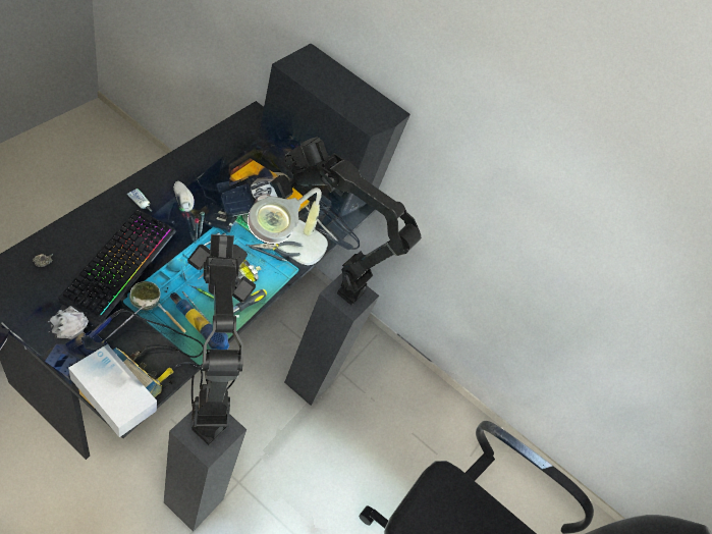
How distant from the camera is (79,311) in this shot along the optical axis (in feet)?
5.616

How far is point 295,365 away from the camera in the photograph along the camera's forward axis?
7.702 ft

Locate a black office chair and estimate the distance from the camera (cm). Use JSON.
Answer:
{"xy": [463, 529], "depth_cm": 191.0}

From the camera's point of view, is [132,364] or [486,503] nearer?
[132,364]

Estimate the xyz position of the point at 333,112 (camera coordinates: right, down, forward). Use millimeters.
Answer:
(-69, -470, 1930)

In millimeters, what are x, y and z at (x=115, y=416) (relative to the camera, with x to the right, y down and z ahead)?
(-546, 338, 1426)

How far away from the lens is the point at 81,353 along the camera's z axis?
164.8cm

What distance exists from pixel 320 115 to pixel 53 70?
59.89 inches

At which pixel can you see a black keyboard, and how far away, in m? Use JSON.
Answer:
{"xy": [99, 301], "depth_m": 1.724}

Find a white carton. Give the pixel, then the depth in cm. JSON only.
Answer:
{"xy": [122, 415], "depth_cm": 143.1}

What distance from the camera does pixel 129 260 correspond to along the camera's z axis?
5.983 feet

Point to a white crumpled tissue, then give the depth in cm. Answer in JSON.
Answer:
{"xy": [66, 328], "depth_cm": 167.1}

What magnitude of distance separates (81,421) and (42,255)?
1.687 feet

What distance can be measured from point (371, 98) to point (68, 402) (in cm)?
127.9

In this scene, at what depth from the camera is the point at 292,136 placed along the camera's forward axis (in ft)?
6.891

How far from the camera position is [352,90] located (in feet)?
6.566

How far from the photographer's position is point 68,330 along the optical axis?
167.1 centimetres

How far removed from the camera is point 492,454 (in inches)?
83.22

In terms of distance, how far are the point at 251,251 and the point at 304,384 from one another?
2.115ft

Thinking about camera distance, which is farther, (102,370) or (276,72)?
(276,72)

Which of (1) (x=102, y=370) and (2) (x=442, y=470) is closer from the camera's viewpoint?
(1) (x=102, y=370)

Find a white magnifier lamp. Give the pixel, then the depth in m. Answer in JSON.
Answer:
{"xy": [280, 216], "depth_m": 1.732}
